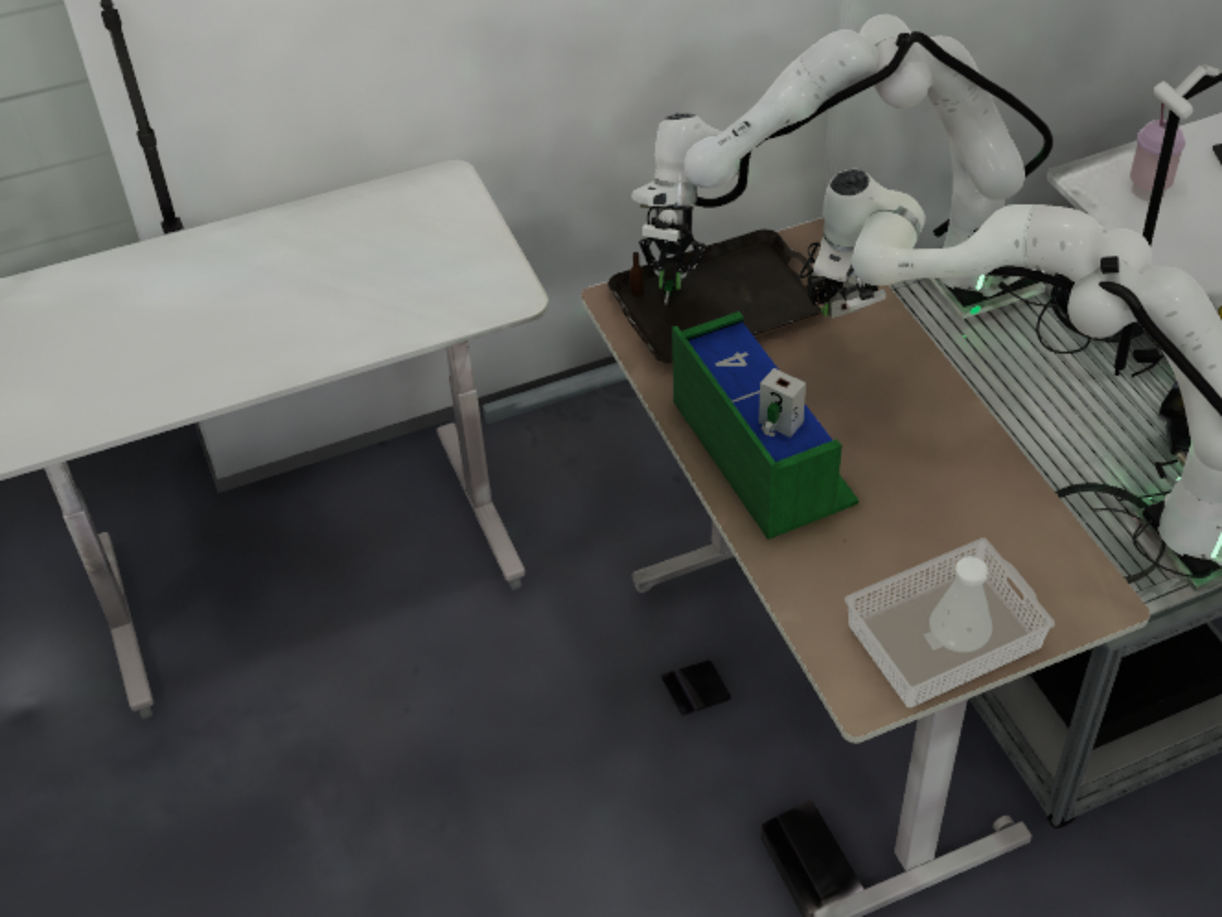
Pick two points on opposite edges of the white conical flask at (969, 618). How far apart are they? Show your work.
Actual size ≈ 10.1 cm
Opposite edges: (938, 603), (991, 630)
Size in the image = √((991 - 938)² + (630 - 603)²) = 59 px
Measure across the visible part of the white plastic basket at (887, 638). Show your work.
Actual size ≈ 29.6 cm
Opposite edges: (870, 655), (1026, 583)
Size in the image = √((1026 - 870)² + (655 - 583)²) = 172 px
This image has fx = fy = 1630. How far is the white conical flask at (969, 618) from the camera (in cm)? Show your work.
Depth = focal length · actual size / size in the image = 1630 · 10.1 / 59 = 279.0 cm
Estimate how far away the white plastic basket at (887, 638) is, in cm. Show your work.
Depth = focal length · actual size / size in the image = 1630 · 29.6 / 172 = 280.5 cm
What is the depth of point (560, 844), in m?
3.505
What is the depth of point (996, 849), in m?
3.427
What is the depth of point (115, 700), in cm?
375.4
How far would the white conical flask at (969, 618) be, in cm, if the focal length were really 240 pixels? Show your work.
Depth = focal length · actual size / size in the image = 240 · 10.1 / 59 = 41.1 cm
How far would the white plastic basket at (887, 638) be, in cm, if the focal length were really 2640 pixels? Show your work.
Depth = focal length · actual size / size in the image = 2640 · 29.6 / 172 = 454.3 cm
